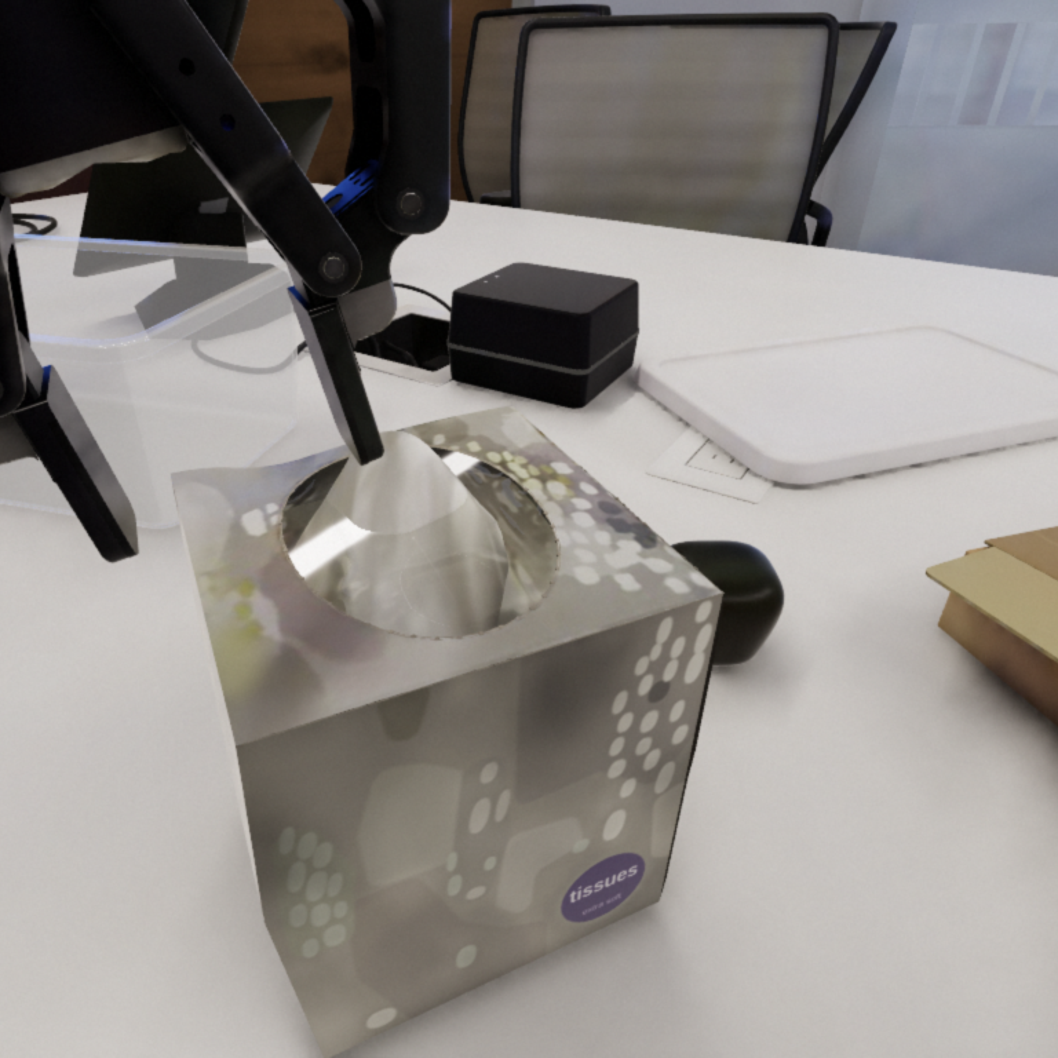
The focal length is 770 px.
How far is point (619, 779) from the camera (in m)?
0.20
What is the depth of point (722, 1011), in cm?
22.4
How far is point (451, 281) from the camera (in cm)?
89.5
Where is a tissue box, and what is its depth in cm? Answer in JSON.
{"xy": [520, 781], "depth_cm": 18.4}
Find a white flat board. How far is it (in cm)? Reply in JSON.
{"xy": [1011, 400], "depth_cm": 55.9}
